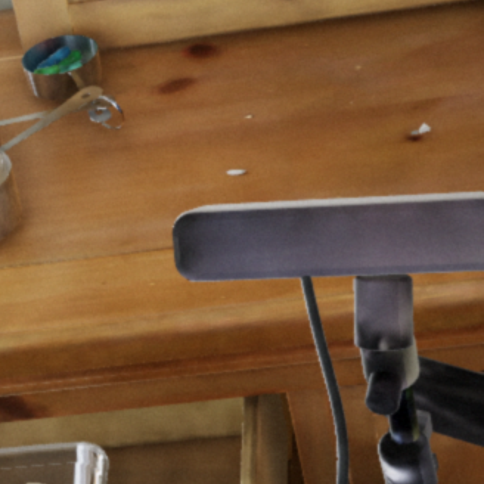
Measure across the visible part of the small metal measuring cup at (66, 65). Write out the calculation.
True size ≈ 5.8 cm
Edge pixels: (26, 76), (98, 58)
Size in pixels = sqrt((98 - 26)^2 + (76 - 58)^2) = 74 px
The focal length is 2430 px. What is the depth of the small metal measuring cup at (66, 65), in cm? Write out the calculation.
Depth = focal length * true size / size in pixels = 2430 * 5.8 / 74 = 190.5 cm
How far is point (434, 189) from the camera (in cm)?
169.0
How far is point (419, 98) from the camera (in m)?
1.798
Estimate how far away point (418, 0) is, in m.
1.906
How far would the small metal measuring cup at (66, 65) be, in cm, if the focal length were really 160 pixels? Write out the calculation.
Depth = focal length * true size / size in pixels = 160 * 5.8 / 74 = 12.5 cm
